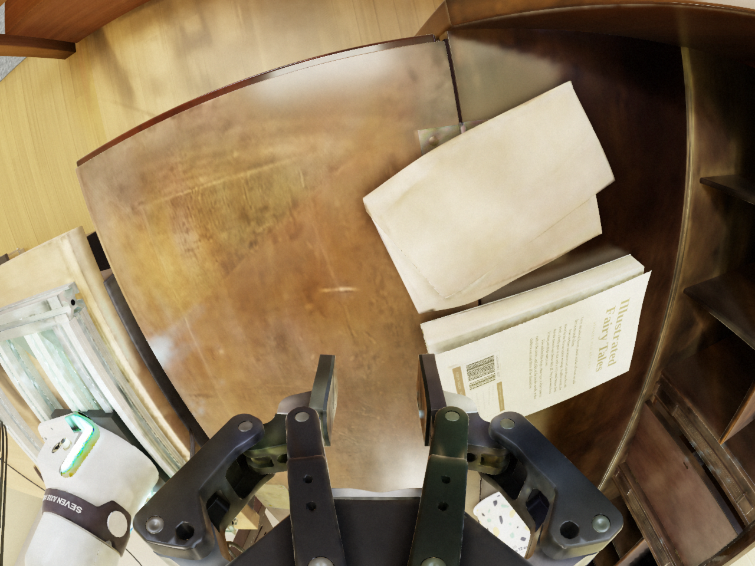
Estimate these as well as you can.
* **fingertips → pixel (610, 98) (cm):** 25
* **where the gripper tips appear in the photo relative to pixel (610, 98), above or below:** below
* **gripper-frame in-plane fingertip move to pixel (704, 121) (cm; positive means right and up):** [30, 16]
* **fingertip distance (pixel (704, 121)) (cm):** 35
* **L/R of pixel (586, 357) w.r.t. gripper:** right
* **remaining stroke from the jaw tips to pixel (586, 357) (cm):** 10
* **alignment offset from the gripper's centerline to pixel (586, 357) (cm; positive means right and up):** [19, -7]
